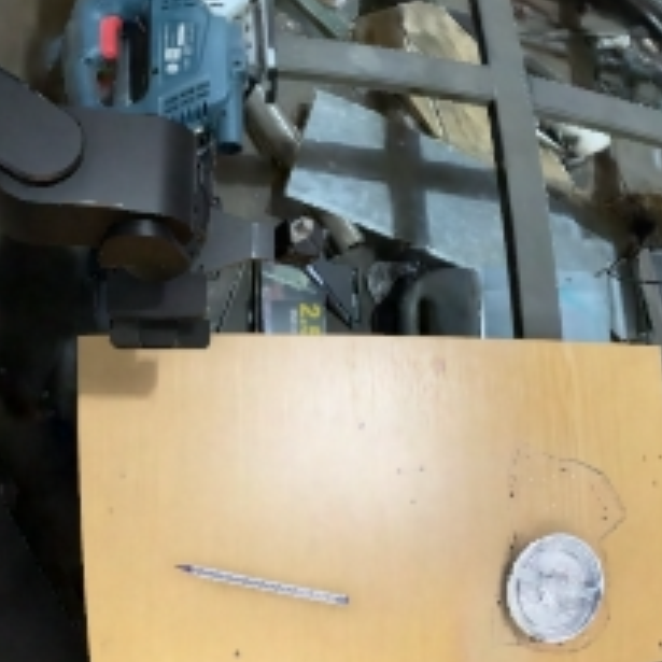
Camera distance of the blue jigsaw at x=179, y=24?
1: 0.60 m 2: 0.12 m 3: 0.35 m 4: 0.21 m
1
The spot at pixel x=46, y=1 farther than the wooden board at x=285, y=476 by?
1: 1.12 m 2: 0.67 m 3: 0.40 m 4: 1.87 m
1
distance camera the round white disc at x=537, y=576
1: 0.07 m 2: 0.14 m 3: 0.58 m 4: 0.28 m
3
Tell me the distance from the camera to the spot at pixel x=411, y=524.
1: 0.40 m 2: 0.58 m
2
